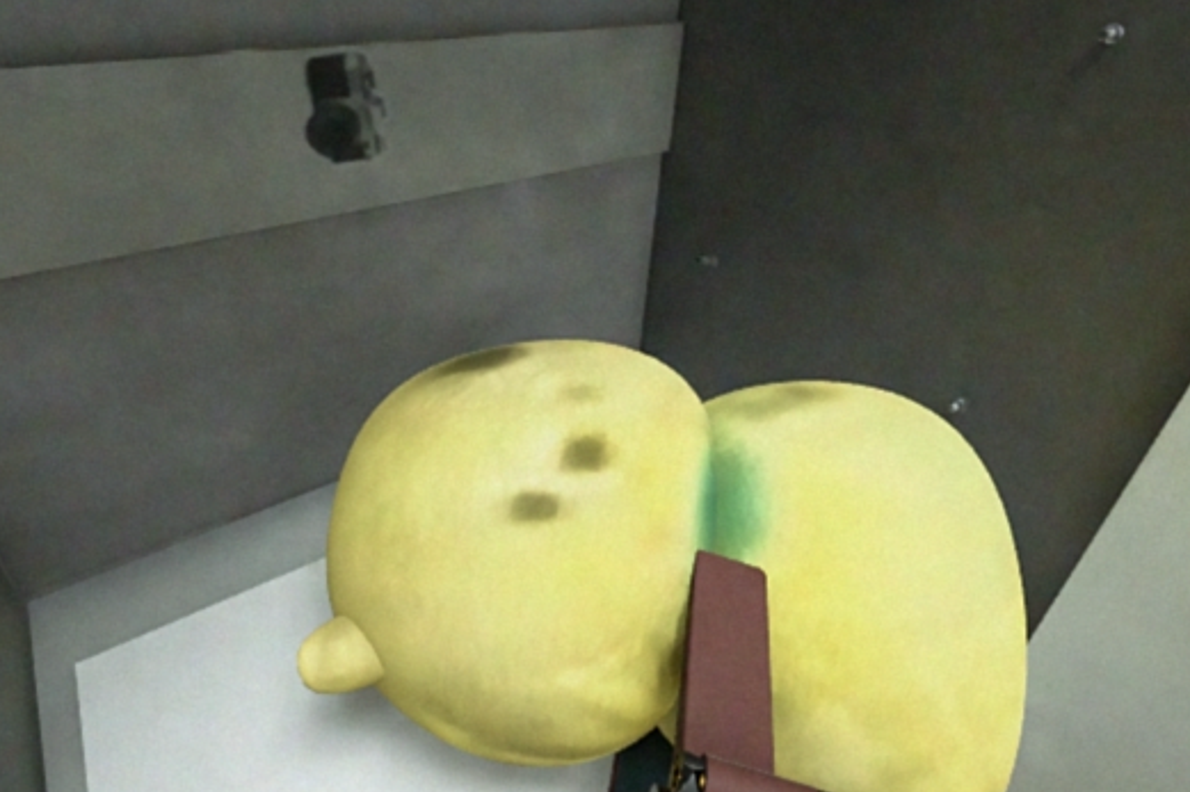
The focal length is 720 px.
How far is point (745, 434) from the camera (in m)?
0.23
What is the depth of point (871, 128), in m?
0.33
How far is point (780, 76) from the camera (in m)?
0.36
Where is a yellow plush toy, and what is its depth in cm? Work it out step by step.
Pixel: (508, 491)
Edge pixels: (342, 469), (1025, 679)
Apparent size = √((1025 - 342)² + (679 - 469)²) = 715 px
Physical size ≈ 20.4 cm
Distance from the camera = focal length × physical size / apparent size = 720 × 20.4 / 715 = 20.5 cm
